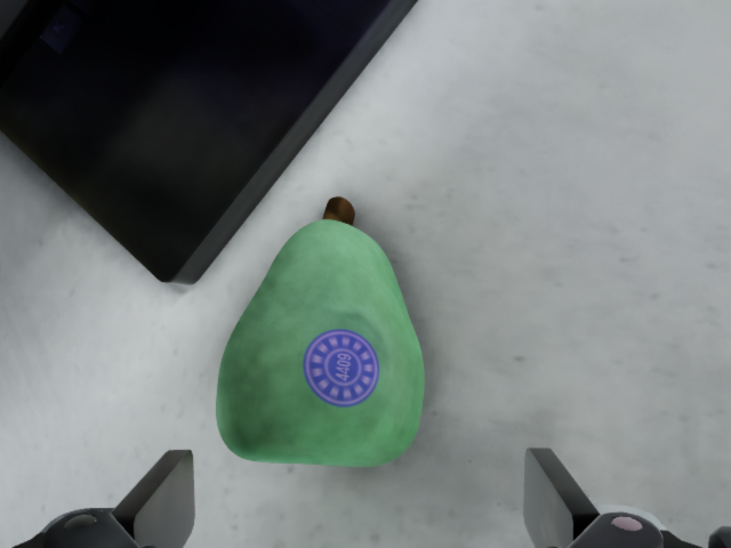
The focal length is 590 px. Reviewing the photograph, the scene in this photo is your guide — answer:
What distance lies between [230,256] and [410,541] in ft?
0.40

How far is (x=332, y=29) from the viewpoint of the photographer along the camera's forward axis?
20.9 cm

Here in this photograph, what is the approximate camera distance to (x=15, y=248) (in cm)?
25.3

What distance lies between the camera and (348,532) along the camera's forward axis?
212 mm

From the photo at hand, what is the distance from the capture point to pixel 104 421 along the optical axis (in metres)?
0.24

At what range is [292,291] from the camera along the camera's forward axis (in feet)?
0.55

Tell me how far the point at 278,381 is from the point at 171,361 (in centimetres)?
9.5

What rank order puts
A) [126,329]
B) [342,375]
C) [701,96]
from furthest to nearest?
[126,329], [701,96], [342,375]

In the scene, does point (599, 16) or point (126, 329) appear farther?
point (126, 329)

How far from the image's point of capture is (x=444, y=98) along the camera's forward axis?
0.21m

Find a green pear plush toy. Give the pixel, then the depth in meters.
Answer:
[323, 289], 0.170 meters

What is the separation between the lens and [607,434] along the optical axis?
195 millimetres

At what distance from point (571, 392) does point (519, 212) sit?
63mm

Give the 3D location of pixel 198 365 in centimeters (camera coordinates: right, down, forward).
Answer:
(-6.4, 3.5, 23.0)

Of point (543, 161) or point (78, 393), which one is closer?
point (543, 161)

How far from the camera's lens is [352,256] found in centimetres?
18.3

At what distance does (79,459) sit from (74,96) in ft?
0.47

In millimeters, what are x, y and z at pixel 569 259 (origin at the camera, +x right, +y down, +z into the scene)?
(69, -5, 201)
